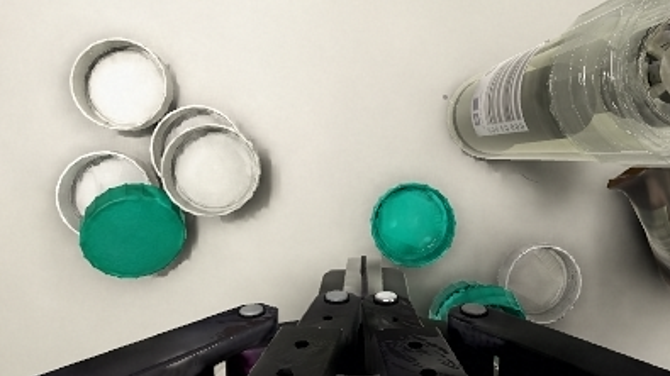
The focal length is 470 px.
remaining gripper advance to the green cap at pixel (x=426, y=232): 0.080 m
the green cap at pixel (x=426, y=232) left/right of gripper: right
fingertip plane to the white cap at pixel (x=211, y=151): 0.057 m
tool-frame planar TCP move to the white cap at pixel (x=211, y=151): 0.069 m to the left and 0.040 m up
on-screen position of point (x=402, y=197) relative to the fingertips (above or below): above
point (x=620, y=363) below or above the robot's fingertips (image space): below
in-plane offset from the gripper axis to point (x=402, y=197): 0.017 m to the right and 0.016 m up
